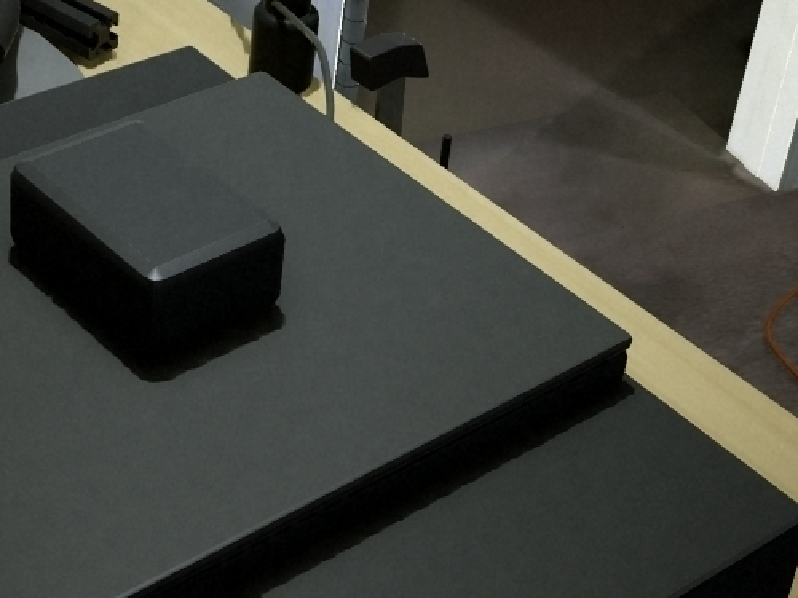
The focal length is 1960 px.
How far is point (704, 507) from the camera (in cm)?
78.6
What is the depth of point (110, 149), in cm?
83.4
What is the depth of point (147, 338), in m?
0.778
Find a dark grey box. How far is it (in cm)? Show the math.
Location: (139, 265)
Opposite edges: (50, 150), (244, 320)
Apparent size = √((244 - 50)² + (320 - 150)²) = 258 px
Actual size ≈ 11.1 cm
Depth = focal length × actual size / apparent size = 1960 × 11.1 / 258 = 84.3 cm
